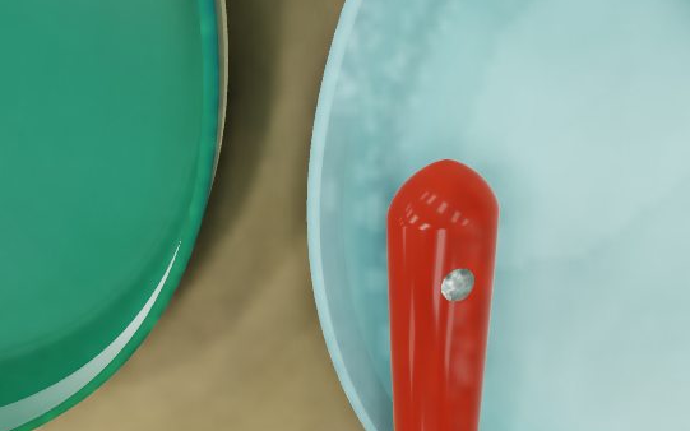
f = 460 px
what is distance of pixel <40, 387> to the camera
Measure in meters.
0.110 meters from the camera.

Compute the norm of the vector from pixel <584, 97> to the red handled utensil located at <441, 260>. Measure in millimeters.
It's about 41 millimeters.

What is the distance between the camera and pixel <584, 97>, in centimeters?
About 7.4 centimeters.

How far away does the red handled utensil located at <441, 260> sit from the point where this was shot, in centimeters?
Its depth is about 6.2 centimeters.

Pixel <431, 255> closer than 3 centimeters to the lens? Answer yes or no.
No

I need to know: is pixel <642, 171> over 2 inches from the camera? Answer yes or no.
Yes

